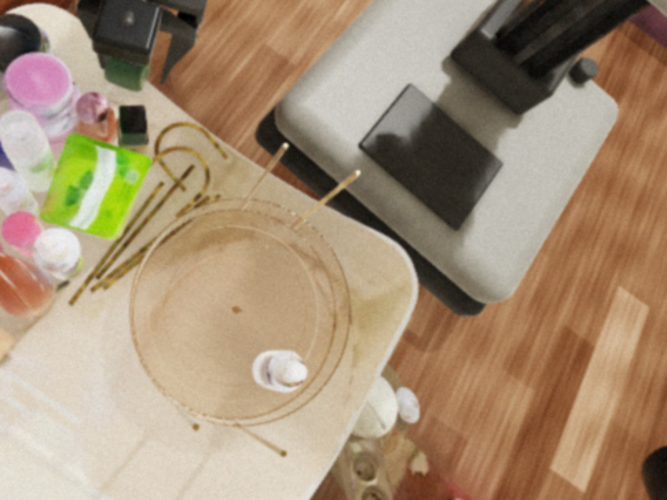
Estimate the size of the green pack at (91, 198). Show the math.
Real size ≈ 9.6 cm
Opposite edges: (80, 231), (111, 144)
Size in the image = √((111 - 80)² + (231 - 144)²) = 92 px
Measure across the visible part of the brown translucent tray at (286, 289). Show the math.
Real size ≈ 25.0 cm
Opposite edges: (181, 215), (298, 409)
Size in the image = √((298 - 181)² + (409 - 215)²) = 227 px
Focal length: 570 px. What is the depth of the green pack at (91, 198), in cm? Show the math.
Depth = focal length · real size / size in the image = 570 · 9.6 / 92 = 59.5 cm
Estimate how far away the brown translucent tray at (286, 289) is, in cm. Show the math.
Depth = focal length · real size / size in the image = 570 · 25.0 / 227 = 62.8 cm
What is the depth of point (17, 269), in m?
0.501
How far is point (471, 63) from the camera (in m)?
0.929
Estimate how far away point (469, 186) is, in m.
0.884
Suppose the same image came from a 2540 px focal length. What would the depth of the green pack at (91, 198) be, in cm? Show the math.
Depth = focal length · real size / size in the image = 2540 · 9.6 / 92 = 265.0 cm
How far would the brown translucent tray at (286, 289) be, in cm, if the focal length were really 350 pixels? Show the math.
Depth = focal length · real size / size in the image = 350 · 25.0 / 227 = 38.5 cm
